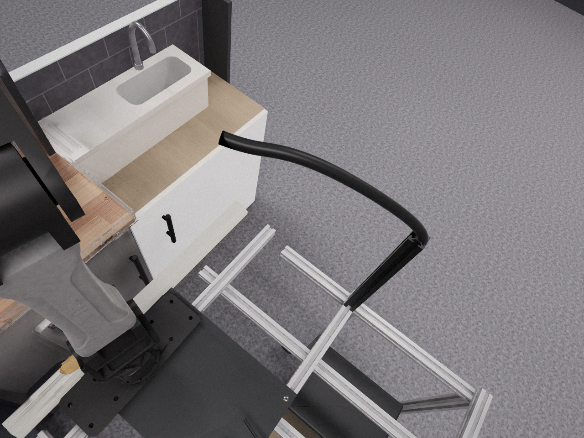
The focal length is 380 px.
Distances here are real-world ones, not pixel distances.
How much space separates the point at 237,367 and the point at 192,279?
0.715m

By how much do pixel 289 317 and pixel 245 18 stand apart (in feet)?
5.086

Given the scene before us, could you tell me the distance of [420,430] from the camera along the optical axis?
1124mm

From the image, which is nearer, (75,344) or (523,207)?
(75,344)

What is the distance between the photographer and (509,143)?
5.932ft

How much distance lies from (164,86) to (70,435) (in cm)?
73.7

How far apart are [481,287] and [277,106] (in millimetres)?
1113

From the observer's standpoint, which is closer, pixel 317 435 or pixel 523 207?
pixel 317 435

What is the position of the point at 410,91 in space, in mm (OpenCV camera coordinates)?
(592, -638, 1874)

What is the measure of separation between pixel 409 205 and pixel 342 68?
0.812 m

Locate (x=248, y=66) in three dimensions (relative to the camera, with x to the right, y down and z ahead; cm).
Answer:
(-20.5, -71.4, 176.6)

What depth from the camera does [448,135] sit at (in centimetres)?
176.4

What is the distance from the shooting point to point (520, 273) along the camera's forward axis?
4.769ft

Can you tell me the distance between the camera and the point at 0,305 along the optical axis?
556mm

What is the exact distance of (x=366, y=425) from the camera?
0.786m

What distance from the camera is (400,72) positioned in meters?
1.931

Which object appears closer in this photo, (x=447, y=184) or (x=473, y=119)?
(x=447, y=184)

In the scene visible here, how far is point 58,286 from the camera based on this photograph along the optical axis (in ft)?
0.938

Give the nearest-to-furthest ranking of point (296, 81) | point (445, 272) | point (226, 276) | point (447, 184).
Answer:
1. point (226, 276)
2. point (445, 272)
3. point (447, 184)
4. point (296, 81)

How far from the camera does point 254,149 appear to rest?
30.7 centimetres

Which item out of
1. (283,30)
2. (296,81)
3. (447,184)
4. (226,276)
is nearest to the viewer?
(226,276)

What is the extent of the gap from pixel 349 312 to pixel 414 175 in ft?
3.654

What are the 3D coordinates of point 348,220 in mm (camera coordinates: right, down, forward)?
(216, 4, 1444)
